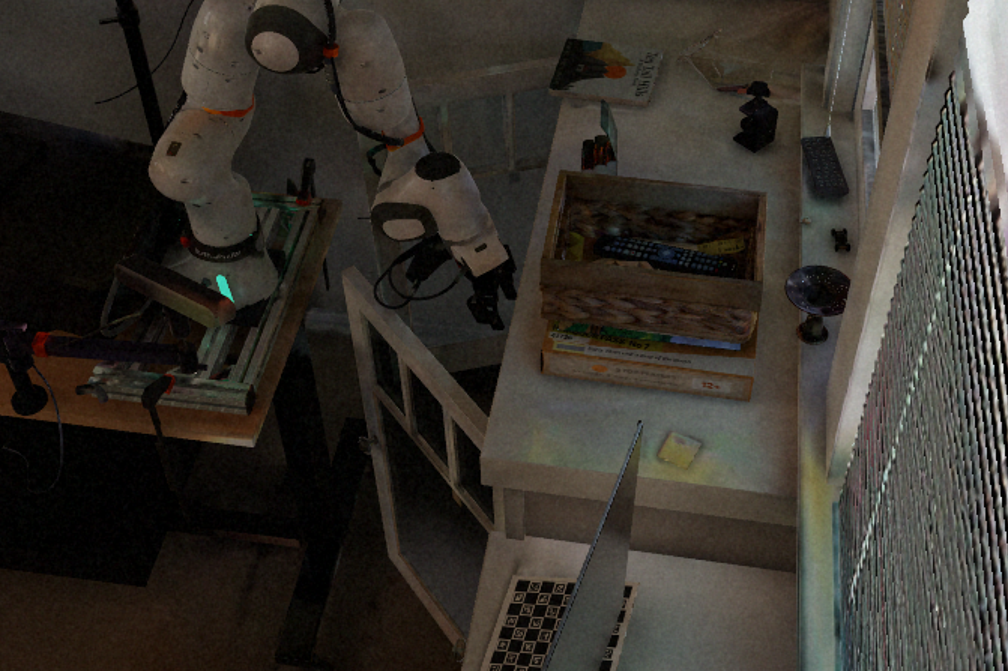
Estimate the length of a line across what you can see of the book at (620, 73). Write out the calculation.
Real size ≈ 18.4 cm
Edges: (556, 66), (656, 78)
Apparent size = √((656 - 556)² + (78 - 66)²) = 101 px
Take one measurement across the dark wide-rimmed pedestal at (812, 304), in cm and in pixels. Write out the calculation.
Real size ≈ 11.0 cm
Edges: (804, 341), (822, 265)
Apparent size = √((822 - 804)² + (341 - 265)²) = 78 px
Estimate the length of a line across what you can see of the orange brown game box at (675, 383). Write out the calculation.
Real size ≈ 29.5 cm
Edges: (540, 365), (750, 393)
Apparent size = √((750 - 540)² + (393 - 365)²) = 212 px
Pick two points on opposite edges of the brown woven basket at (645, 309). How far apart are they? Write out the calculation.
Real size ≈ 30.0 cm
Edges: (544, 245), (764, 269)
Apparent size = √((764 - 544)² + (269 - 245)²) = 221 px
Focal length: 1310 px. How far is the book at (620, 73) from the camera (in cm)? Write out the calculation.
Distance from the camera = focal length × real size / apparent size = 1310 × 18.4 / 101 = 238.7 cm
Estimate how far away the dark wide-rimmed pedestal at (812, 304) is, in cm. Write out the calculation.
Distance from the camera = focal length × real size / apparent size = 1310 × 11.0 / 78 = 184.7 cm
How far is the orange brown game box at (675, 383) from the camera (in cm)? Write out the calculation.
Distance from the camera = focal length × real size / apparent size = 1310 × 29.5 / 212 = 182.3 cm
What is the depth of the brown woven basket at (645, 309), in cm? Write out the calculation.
Distance from the camera = focal length × real size / apparent size = 1310 × 30.0 / 221 = 177.8 cm
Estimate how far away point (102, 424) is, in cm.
219.5
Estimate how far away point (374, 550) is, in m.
2.941
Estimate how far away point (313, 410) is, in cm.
260.4
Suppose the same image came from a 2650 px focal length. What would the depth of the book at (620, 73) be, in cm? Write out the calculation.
Distance from the camera = focal length × real size / apparent size = 2650 × 18.4 / 101 = 482.8 cm
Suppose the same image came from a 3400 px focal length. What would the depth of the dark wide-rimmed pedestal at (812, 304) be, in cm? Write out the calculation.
Distance from the camera = focal length × real size / apparent size = 3400 × 11.0 / 78 = 479.5 cm
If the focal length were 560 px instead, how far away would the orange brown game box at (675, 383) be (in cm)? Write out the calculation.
Distance from the camera = focal length × real size / apparent size = 560 × 29.5 / 212 = 77.9 cm
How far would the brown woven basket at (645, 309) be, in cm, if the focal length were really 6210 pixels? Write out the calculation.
Distance from the camera = focal length × real size / apparent size = 6210 × 30.0 / 221 = 843.0 cm
